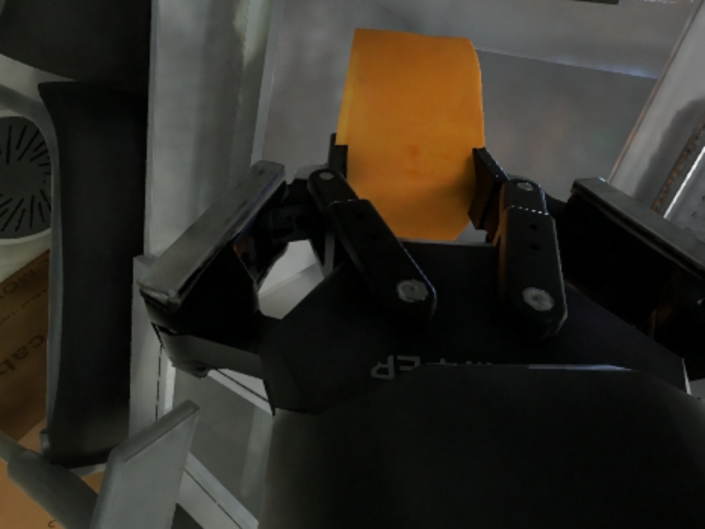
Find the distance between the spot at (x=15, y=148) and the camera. 58.0 cm
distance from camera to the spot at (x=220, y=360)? 8.3 cm
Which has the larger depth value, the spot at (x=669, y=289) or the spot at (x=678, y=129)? The spot at (x=678, y=129)
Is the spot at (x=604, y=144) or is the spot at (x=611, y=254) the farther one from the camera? The spot at (x=604, y=144)
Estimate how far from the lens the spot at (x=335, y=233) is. 9.9 cm
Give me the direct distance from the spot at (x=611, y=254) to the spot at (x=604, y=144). 34.2 cm
